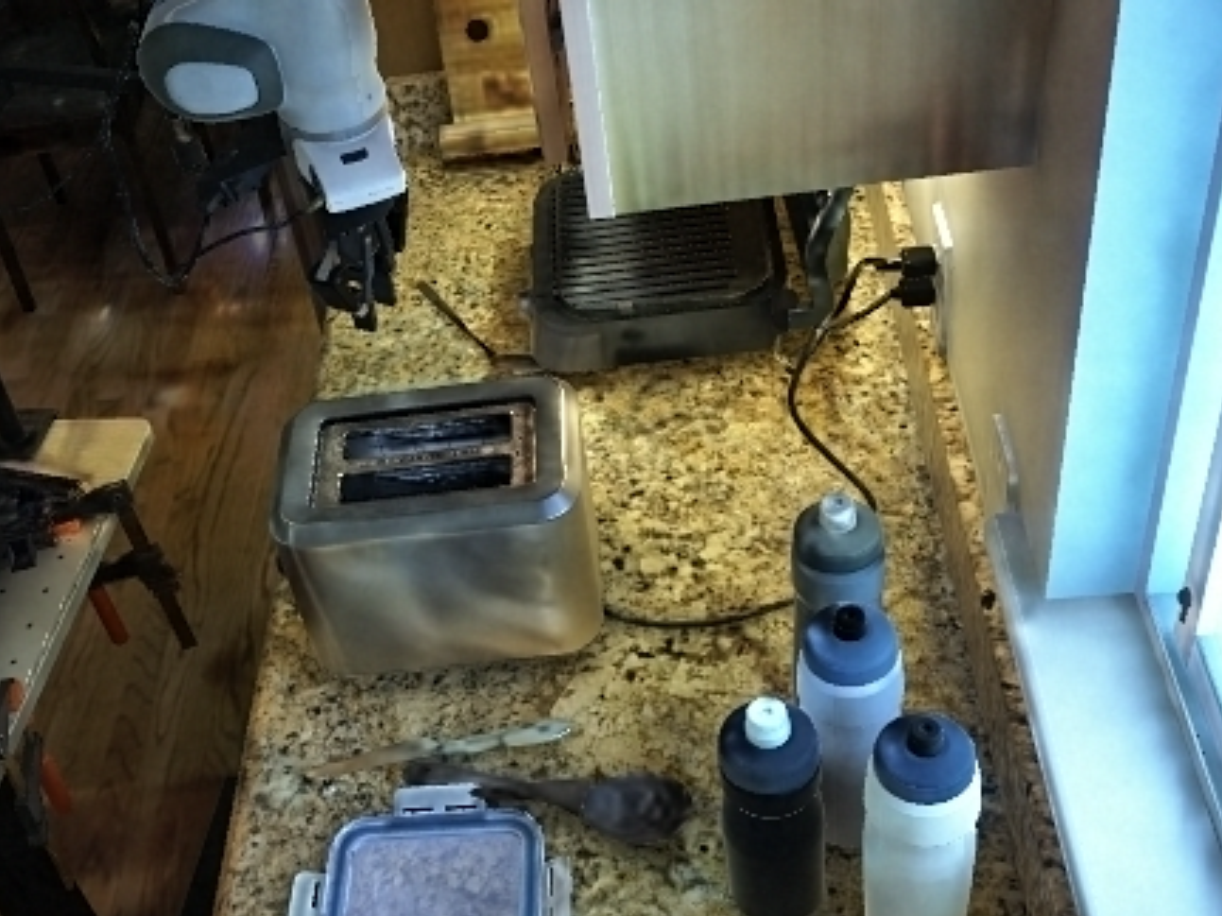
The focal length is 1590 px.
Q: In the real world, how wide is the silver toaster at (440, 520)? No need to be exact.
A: 1 foot
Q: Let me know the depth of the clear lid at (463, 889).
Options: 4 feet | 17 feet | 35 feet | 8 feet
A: 4 feet
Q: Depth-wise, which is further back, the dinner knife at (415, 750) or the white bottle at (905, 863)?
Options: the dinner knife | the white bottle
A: the dinner knife
